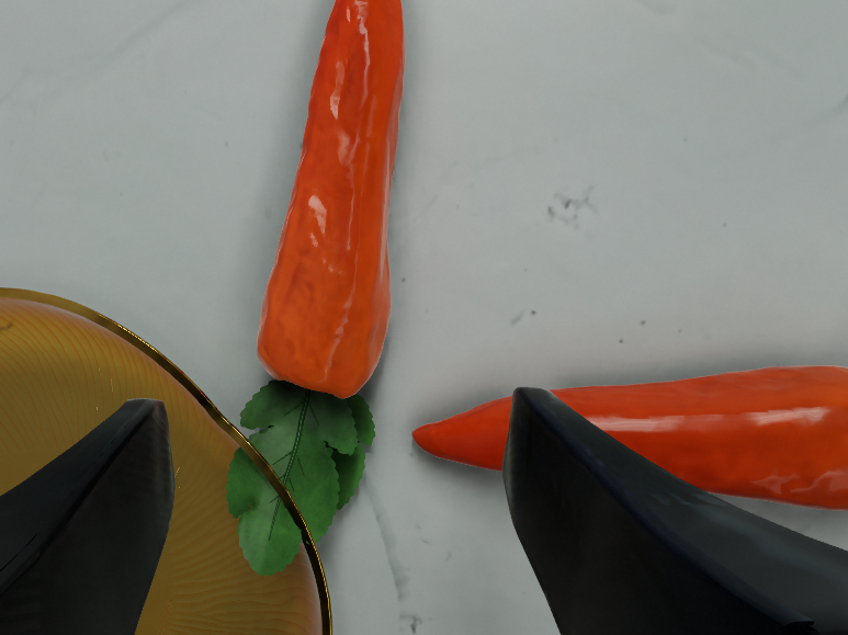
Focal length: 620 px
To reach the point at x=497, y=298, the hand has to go right.
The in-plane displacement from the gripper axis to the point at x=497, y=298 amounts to 0.055 metres to the right and 0.013 metres down.
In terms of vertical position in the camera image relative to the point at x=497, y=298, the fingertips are further down.
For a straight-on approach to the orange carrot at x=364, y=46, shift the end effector 0.009 metres to the right and 0.065 metres up.
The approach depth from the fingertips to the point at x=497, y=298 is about 0.091 metres.
